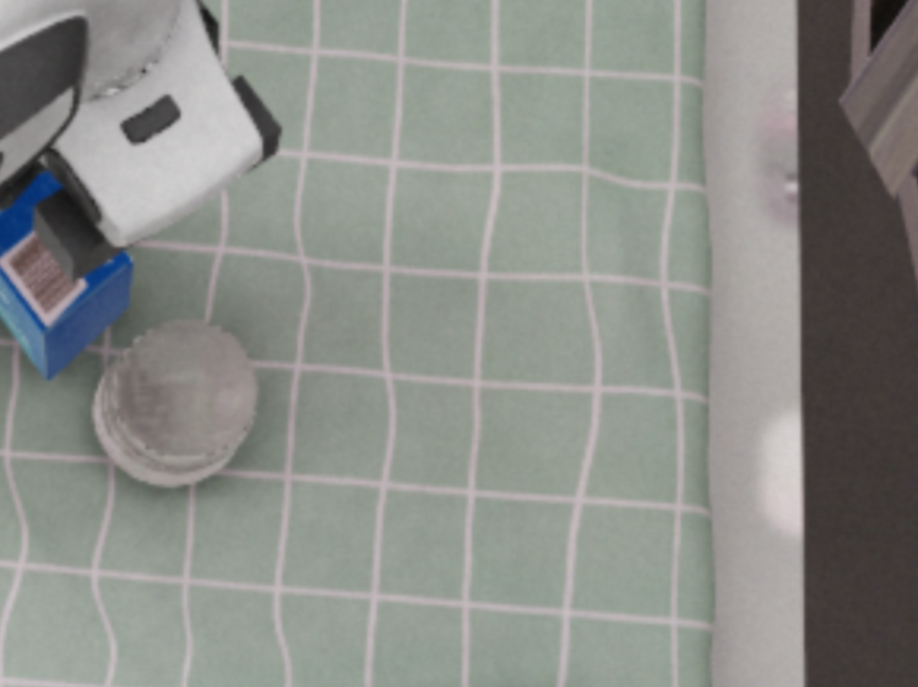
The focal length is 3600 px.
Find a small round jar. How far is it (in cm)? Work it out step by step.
Location: (172, 403)
Edge pixels: (183, 319), (183, 468)
Size in pixels = 468 - 319 = 149 px
True size: about 6.4 cm
Distance from the camera = focal length * true size / size in pixels = 3600 * 6.4 / 149 = 154.6 cm
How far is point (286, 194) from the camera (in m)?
1.57
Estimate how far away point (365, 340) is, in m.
1.55
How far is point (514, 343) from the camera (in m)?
1.56
